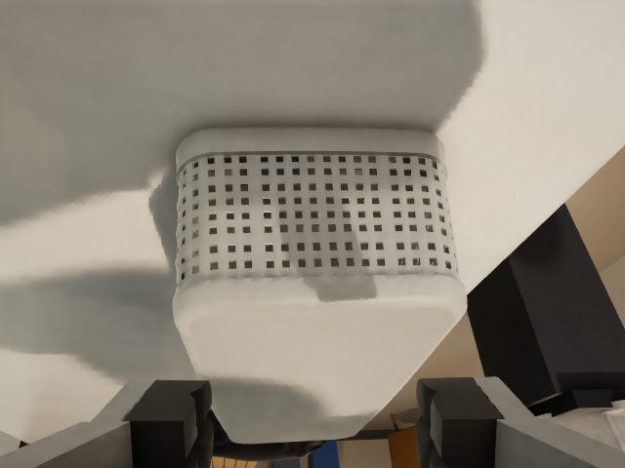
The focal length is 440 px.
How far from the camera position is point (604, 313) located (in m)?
0.606

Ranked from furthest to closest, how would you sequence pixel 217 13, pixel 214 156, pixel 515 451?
1. pixel 214 156
2. pixel 217 13
3. pixel 515 451

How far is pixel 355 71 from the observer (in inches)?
5.15

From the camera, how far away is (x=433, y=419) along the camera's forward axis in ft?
0.238

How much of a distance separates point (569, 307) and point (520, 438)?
2.073 ft

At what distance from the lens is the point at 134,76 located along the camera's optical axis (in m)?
0.128

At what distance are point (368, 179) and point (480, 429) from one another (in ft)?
0.285

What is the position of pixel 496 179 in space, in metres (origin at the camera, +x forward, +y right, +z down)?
(0.178, 0.075, -0.022)

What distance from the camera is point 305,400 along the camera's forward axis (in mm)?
208

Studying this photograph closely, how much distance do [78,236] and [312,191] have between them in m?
0.119

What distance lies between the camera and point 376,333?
13.9 cm

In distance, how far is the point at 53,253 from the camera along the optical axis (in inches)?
8.00

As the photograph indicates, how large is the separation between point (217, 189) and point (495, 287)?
2.010 feet

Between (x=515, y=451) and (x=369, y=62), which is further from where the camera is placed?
(x=369, y=62)

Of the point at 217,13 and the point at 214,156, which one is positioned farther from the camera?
the point at 214,156

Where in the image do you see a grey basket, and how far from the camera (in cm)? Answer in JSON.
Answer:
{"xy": [338, 324], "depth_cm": 13.1}

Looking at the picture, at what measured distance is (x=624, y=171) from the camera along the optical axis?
1.384m

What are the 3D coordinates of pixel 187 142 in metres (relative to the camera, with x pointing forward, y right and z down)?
(0.145, -0.041, -0.030)
